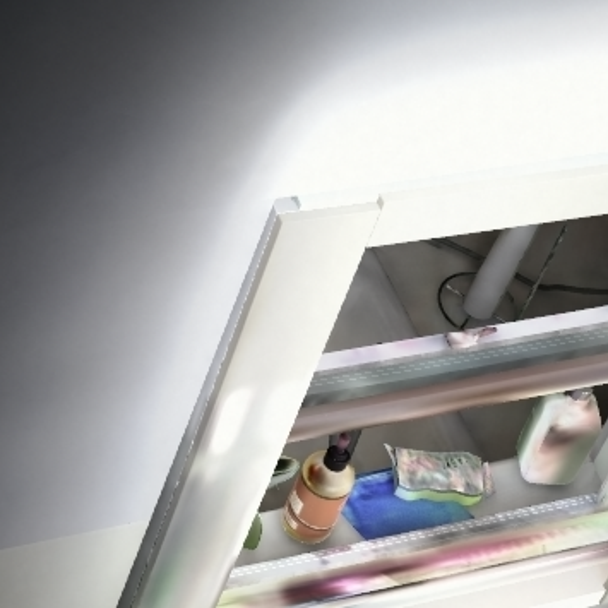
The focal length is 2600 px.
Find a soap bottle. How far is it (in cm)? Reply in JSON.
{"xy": [310, 488], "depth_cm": 310.8}
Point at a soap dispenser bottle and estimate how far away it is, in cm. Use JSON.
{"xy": [548, 441], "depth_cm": 328.0}
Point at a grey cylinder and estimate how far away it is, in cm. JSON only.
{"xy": [482, 290], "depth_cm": 383.5}
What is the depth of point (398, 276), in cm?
389.0
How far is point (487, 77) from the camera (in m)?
2.345
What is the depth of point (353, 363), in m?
2.772
